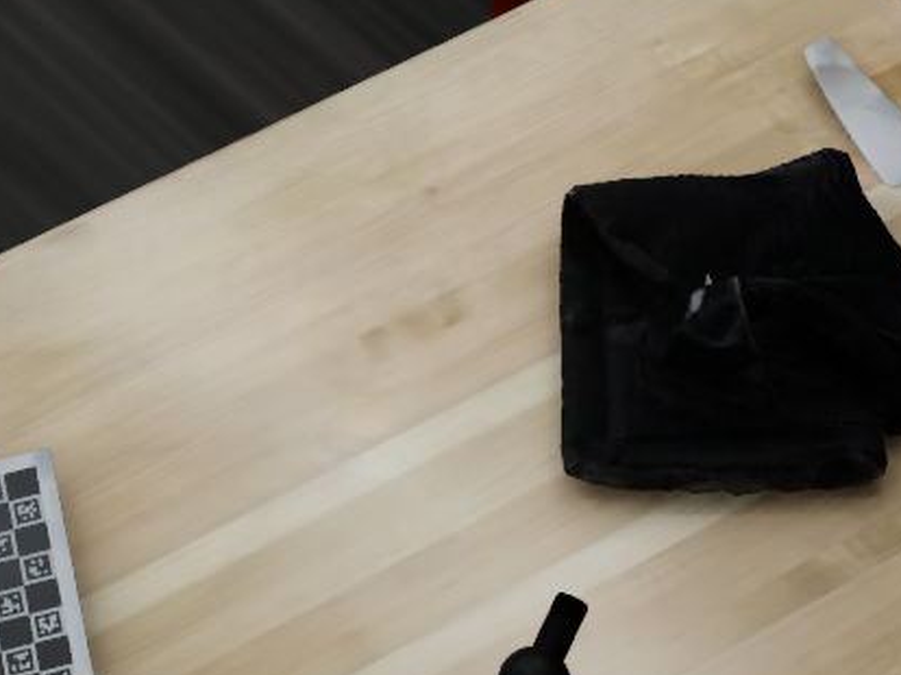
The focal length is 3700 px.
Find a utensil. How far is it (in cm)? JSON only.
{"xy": [886, 136], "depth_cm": 241.6}
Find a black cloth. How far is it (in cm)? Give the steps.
Position in the image: (738, 290)
Edge pixels: (726, 176), (772, 489)
Size in the image = √((772 − 726)² + (489 − 176)²) = 316 px
True size ≈ 20.4 cm
Distance = focal length × true size / size in the image = 3700 × 20.4 / 316 = 238.9 cm
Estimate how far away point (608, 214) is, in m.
2.30
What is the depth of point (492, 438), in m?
2.28
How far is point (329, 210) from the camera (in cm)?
239.1
